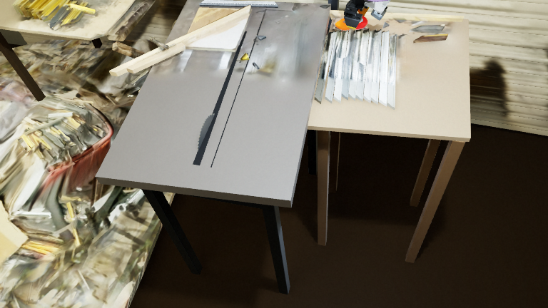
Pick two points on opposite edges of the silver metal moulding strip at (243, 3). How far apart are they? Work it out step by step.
Physical size ≈ 33.4 cm
Opposite edges: (199, 2), (277, 4)
Apparent size = √((277 − 199)² + (4 − 2)²) = 78 px
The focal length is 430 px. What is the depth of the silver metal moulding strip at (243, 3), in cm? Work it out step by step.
Depth = focal length × physical size / apparent size = 430 × 33.4 / 78 = 184.1 cm
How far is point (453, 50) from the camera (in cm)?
156.9
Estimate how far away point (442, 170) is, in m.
1.47
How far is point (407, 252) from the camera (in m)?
2.06
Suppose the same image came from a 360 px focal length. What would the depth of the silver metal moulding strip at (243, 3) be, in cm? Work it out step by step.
Depth = focal length × physical size / apparent size = 360 × 33.4 / 78 = 154.2 cm
